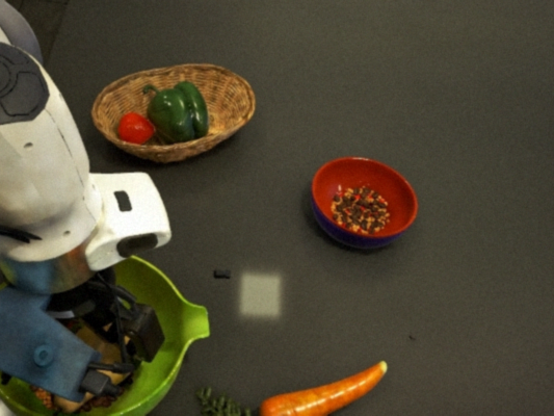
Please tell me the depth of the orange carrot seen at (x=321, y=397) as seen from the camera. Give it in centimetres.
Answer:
66.5 centimetres
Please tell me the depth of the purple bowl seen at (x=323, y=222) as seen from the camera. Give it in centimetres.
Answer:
83.7 centimetres
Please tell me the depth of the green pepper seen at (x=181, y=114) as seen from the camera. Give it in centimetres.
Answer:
86.3 centimetres
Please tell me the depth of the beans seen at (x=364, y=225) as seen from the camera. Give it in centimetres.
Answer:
87.6 centimetres
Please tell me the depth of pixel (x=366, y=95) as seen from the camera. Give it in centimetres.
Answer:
108.2 centimetres
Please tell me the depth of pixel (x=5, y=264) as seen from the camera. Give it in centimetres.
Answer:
47.6 centimetres
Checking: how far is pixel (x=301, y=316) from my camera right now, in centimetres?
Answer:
78.2 centimetres
